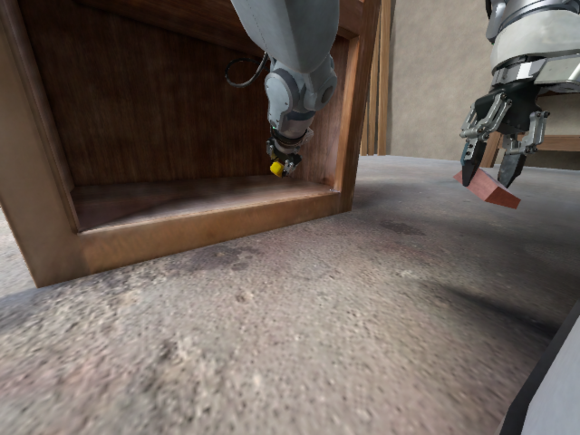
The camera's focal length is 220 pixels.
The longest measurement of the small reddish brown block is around 3 inches.
